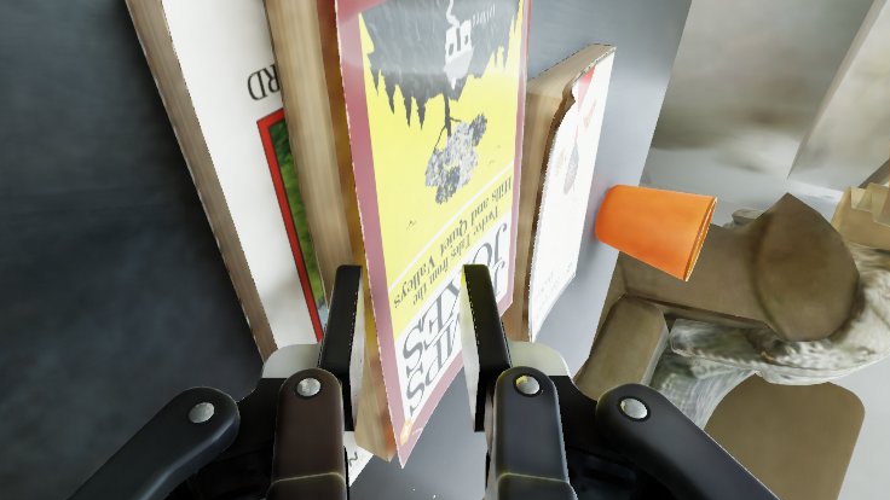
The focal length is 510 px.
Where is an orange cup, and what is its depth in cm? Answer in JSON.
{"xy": [666, 230], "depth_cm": 42.8}
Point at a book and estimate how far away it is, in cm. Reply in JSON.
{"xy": [191, 22], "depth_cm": 9.9}
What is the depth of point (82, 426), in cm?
12.1
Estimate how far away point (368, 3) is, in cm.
10.9
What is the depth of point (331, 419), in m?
0.092
